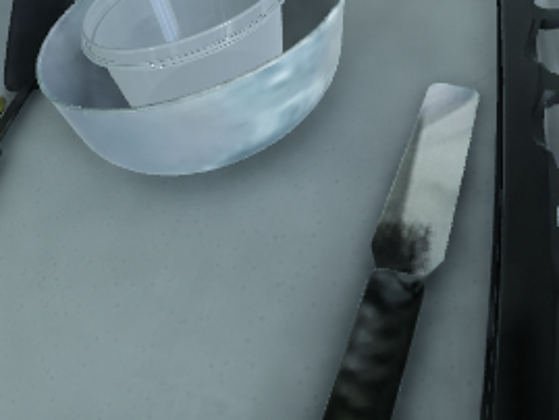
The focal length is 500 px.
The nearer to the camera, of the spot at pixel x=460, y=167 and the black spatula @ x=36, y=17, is the spot at pixel x=460, y=167.
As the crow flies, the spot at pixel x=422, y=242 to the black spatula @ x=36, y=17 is 35.0 cm.
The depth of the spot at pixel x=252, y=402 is 18.8 cm.
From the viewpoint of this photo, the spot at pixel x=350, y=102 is 27.9 cm away.
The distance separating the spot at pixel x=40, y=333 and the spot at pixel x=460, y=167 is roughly 22.5 cm.
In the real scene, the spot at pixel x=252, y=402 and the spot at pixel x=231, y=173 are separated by 12.1 cm, point to point.
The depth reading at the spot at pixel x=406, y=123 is 26.1 cm.
